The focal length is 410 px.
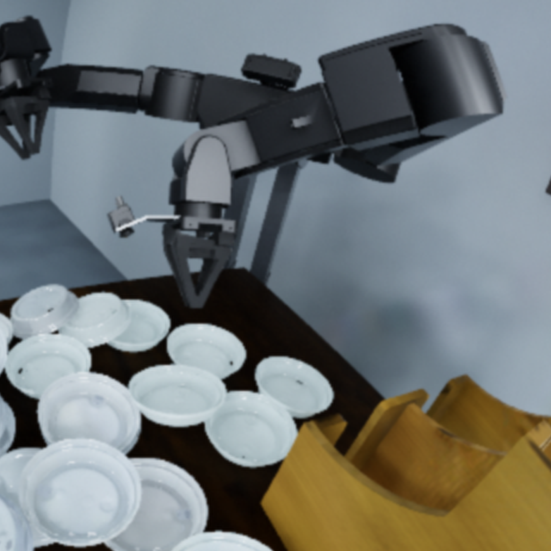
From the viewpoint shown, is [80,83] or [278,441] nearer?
[278,441]

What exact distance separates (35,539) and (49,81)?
549 mm

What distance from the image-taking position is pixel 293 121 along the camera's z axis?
0.430 m

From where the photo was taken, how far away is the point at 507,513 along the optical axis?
13.8 centimetres

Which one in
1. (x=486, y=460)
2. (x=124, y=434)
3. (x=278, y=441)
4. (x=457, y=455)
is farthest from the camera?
(x=278, y=441)

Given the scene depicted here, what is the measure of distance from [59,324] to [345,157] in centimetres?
54.9

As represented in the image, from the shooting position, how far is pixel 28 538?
19.1cm

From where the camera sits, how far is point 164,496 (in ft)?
0.922

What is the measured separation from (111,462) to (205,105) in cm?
65.7

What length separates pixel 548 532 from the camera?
0.120 meters

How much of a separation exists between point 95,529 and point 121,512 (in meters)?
0.025

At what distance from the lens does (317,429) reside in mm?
260

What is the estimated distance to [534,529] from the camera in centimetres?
12.5

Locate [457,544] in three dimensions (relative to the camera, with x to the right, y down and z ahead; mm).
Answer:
(95, 125, 155)

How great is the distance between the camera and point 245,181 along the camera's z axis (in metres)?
0.907

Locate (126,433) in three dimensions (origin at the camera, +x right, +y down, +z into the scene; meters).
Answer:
(-0.131, 0.136, 0.322)

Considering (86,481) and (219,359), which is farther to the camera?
(219,359)
